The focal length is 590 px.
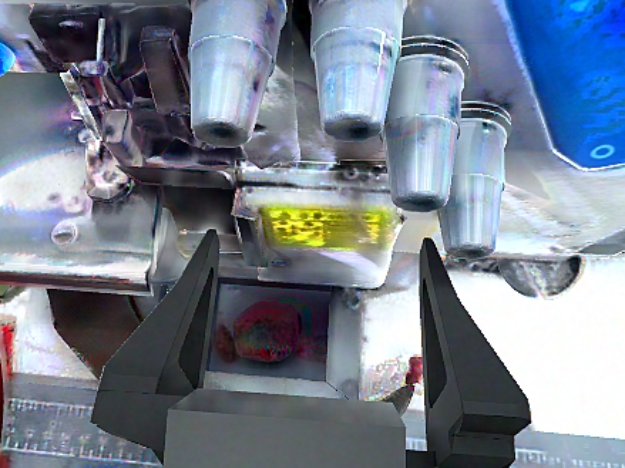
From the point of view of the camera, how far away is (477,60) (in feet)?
0.570

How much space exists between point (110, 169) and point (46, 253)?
0.044 metres

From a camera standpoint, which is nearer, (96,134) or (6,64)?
(6,64)

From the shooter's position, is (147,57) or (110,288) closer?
(147,57)

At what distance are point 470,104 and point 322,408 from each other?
0.367 ft

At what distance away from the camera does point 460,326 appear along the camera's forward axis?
199 mm

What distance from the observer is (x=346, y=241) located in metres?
0.251

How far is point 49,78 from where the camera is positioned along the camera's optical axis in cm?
26.0

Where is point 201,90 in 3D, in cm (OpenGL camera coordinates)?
(-2.7, 3.4, -13.8)

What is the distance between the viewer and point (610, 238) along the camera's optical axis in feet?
0.996

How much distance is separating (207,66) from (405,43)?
6.0 cm

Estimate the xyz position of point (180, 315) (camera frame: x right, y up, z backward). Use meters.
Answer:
(-0.046, -0.027, -0.203)

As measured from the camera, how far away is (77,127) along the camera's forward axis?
0.825 ft

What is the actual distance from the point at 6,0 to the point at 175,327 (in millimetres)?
114

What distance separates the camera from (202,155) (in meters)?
0.231

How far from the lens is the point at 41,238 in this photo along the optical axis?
23.7 cm

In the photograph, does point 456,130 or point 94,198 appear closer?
point 456,130
